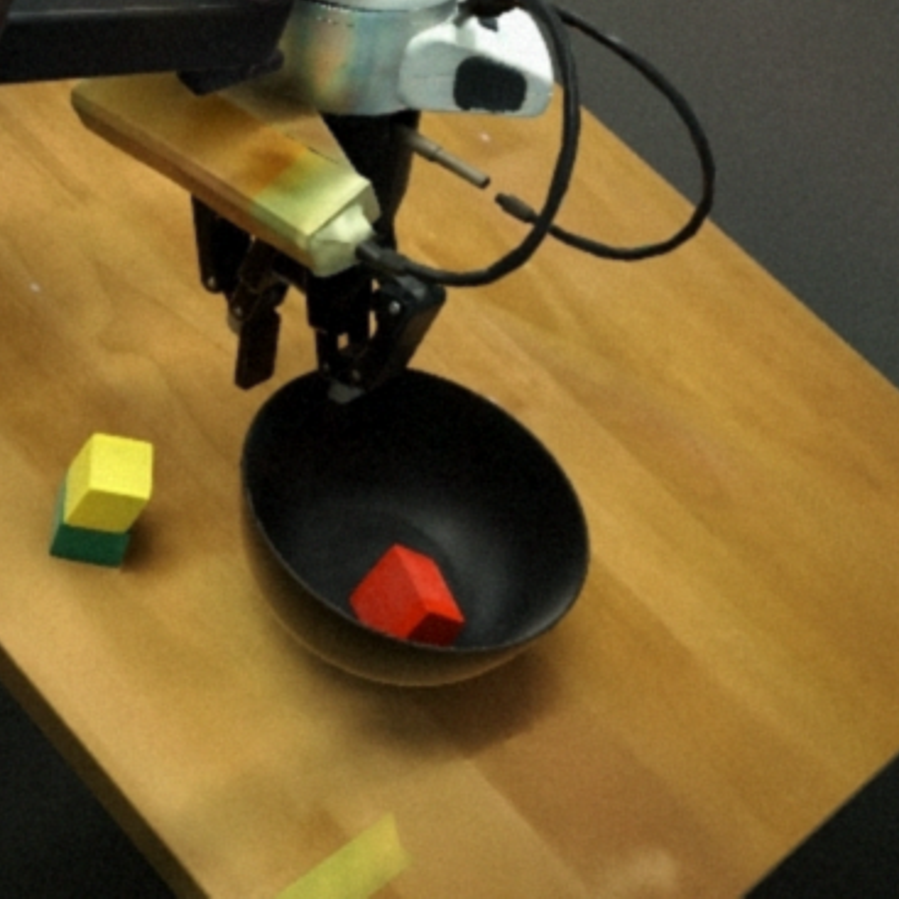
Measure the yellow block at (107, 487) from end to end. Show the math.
Actual span ≈ 4.2 cm
Edge pixels: (102, 528), (115, 436)
Span in pixels = √((115 − 102)² + (528 − 436)²) = 93 px
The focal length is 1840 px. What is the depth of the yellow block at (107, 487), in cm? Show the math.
Depth = focal length × actual span / span in pixels = 1840 × 4.2 / 93 = 83.1 cm
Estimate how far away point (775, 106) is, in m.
1.213
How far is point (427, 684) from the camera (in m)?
0.839
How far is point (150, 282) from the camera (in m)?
0.986
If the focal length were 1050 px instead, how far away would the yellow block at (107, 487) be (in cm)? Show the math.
Depth = focal length × actual span / span in pixels = 1050 × 4.2 / 93 = 47.4 cm
